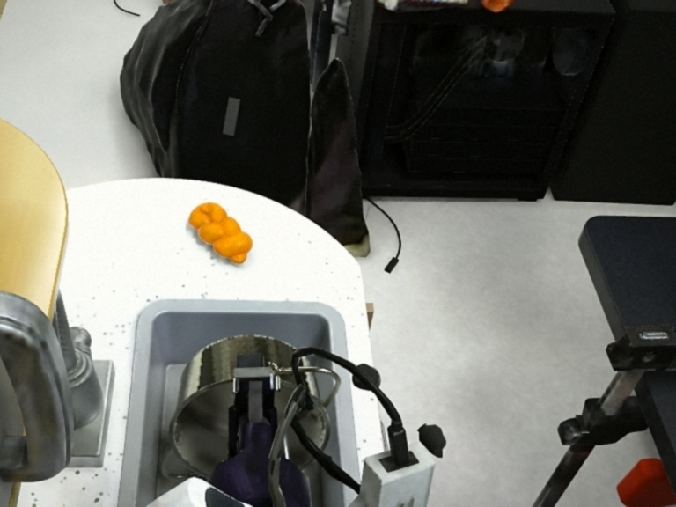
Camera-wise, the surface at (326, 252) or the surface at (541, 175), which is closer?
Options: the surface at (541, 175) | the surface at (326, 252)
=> the surface at (326, 252)
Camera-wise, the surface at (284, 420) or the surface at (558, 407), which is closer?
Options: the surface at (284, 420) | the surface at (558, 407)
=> the surface at (284, 420)
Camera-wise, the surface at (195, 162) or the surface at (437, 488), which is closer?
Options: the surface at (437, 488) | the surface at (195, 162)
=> the surface at (437, 488)
